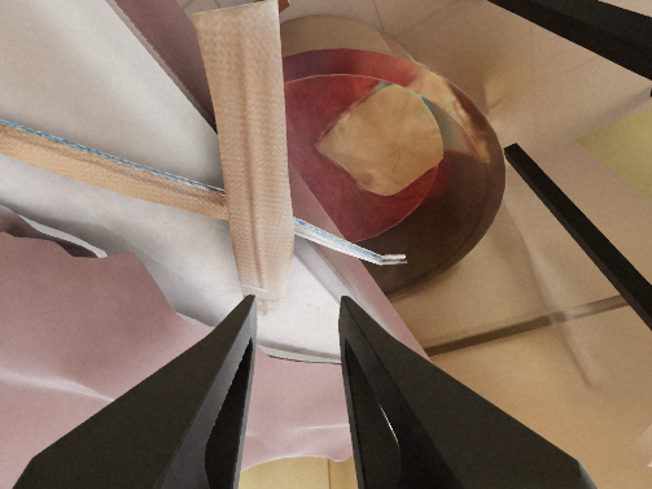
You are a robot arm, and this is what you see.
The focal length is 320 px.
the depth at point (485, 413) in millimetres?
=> 55
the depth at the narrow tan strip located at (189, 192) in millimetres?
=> 100
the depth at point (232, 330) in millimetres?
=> 80
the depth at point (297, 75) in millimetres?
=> 479
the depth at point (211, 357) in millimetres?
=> 66
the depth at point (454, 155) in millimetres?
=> 828
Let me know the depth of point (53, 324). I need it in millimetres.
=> 102
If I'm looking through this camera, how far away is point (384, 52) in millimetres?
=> 482
